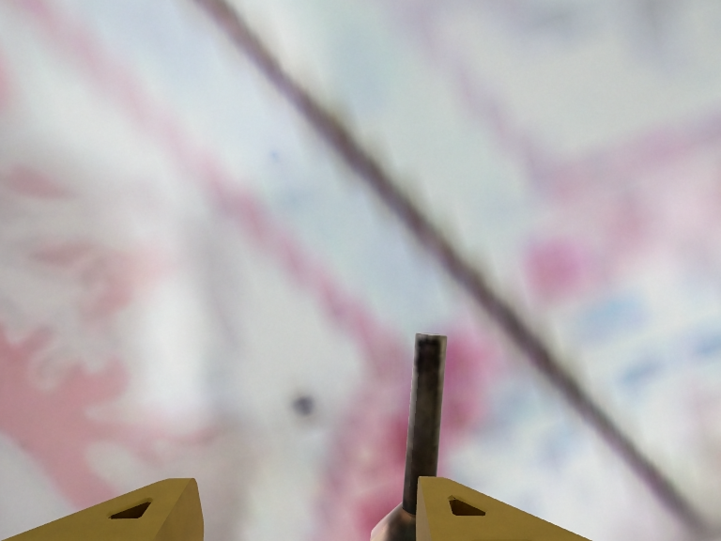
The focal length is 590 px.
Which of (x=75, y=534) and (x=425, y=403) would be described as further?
(x=425, y=403)

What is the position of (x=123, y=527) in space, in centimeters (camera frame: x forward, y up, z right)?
(7.9, -3.4, -3.2)

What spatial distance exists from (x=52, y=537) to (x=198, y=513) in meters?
0.026

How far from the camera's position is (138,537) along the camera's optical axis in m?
0.077

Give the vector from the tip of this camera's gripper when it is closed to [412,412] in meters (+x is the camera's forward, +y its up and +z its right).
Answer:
(0.052, 0.001, 0.022)

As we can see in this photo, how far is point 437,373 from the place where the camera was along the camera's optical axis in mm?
150

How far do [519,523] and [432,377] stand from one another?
0.070 metres

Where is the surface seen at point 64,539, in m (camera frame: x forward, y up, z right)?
(0.076, -0.035, -0.038)

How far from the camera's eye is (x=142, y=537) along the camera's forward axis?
77mm

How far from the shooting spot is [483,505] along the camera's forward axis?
0.085m

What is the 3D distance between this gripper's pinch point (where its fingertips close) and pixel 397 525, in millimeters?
59

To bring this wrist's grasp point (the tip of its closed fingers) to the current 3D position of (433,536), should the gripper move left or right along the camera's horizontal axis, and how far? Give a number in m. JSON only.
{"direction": "right", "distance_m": 0.018}

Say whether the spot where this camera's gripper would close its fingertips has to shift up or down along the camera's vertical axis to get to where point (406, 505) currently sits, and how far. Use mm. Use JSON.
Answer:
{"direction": "down", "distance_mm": 22}

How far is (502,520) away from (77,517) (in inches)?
2.31

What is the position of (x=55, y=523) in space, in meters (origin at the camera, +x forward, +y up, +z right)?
(0.080, -0.034, -0.041)

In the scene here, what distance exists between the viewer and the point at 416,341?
15.2cm

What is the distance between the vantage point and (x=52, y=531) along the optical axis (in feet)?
0.257

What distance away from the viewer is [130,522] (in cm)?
8.0

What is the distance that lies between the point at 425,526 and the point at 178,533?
0.036 m

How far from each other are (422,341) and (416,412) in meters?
0.018

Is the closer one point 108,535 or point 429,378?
point 108,535

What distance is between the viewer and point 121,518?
0.081 m

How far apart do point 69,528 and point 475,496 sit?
5.7 centimetres

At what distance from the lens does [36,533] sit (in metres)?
0.078

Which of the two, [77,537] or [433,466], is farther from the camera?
[433,466]
